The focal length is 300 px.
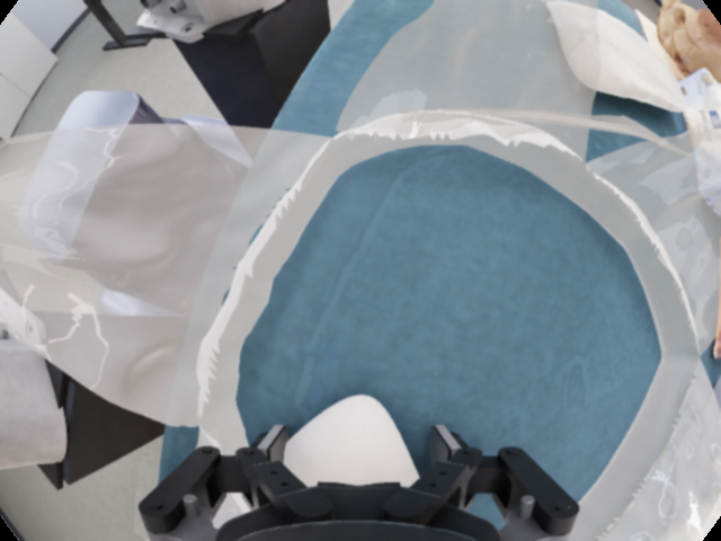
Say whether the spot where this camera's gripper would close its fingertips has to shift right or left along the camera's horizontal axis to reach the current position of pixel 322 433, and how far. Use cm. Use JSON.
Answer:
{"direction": "left", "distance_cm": 1.9}

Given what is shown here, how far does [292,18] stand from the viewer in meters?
0.24

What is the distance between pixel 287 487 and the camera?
0.08 meters

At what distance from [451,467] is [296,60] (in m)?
0.41

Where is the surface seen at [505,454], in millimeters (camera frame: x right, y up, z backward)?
(62, -79, -102)

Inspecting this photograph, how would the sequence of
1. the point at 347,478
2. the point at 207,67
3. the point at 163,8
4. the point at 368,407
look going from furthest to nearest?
the point at 207,67 > the point at 163,8 > the point at 368,407 > the point at 347,478

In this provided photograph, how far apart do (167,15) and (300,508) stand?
1.440ft

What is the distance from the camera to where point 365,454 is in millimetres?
127

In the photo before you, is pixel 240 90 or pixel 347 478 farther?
pixel 240 90

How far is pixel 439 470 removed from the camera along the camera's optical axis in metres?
0.09

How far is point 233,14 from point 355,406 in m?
0.34

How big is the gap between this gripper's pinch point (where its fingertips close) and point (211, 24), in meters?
0.37

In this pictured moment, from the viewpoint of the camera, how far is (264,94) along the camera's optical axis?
314mm

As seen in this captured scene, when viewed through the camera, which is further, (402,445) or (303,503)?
(402,445)

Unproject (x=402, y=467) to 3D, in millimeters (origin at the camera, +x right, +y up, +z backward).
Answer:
(22, -100, -130)

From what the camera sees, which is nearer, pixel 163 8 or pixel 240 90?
pixel 163 8

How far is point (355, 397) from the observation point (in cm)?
15.1

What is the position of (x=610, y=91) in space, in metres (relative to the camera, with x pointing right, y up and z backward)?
(0.231, 0.165, -0.174)

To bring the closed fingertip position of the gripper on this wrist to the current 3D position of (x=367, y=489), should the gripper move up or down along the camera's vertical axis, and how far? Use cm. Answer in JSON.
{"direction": "up", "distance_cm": 2.1}

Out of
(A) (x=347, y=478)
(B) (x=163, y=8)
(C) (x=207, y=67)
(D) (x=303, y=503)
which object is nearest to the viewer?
(D) (x=303, y=503)

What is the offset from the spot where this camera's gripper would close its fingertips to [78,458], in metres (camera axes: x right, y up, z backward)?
(-0.291, -0.095, -0.010)

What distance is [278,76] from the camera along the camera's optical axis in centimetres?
28.8

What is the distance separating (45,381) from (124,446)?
16.2 cm

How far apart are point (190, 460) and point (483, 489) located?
0.12m

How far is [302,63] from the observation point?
12.45 inches

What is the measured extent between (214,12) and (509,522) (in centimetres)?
39.8

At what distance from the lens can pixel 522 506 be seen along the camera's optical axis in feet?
0.22
